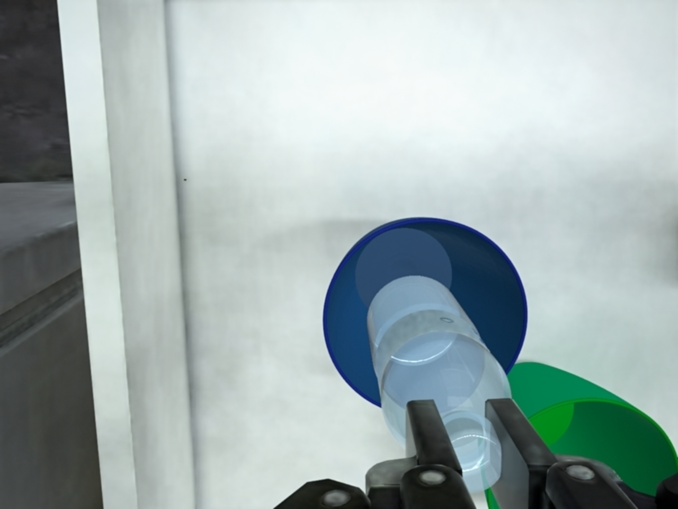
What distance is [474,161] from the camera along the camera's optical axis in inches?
12.54

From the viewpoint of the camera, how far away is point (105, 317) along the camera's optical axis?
0.770 feet

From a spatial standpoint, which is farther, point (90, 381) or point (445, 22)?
point (90, 381)

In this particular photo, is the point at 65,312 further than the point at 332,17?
Yes

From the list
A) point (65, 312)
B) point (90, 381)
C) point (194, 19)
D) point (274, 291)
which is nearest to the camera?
point (194, 19)

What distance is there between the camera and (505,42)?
309 mm

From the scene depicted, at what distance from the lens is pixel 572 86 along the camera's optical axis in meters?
0.313

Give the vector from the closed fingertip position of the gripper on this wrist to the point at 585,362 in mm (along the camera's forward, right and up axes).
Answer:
(171, 97, -10)

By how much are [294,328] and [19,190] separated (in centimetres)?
58.7

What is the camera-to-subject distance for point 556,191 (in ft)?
1.056

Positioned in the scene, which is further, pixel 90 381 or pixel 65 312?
pixel 90 381

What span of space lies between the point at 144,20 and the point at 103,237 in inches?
3.90

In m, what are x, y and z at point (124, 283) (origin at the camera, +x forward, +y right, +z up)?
(0.238, -0.078, -0.011)

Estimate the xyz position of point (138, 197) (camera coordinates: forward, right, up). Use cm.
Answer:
(25.7, -7.8, 2.2)

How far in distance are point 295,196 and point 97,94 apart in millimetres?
120

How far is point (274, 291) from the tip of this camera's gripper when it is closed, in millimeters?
176

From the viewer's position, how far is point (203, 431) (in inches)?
13.50

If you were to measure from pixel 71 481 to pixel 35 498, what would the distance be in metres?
0.058

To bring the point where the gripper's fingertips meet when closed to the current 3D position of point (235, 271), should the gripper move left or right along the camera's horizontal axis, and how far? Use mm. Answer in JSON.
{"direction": "left", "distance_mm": 81}

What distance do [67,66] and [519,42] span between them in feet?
0.657

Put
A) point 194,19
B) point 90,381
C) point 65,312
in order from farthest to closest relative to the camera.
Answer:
point 90,381 → point 65,312 → point 194,19

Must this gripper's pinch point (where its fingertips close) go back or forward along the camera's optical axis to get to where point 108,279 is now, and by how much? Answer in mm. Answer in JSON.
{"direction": "forward", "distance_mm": 65}

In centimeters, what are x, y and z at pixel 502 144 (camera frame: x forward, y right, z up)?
(31.7, 7.9, 5.3)

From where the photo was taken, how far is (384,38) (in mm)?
308

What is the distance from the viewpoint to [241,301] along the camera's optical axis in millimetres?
330

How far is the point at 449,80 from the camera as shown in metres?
0.312

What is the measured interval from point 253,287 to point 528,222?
0.460ft
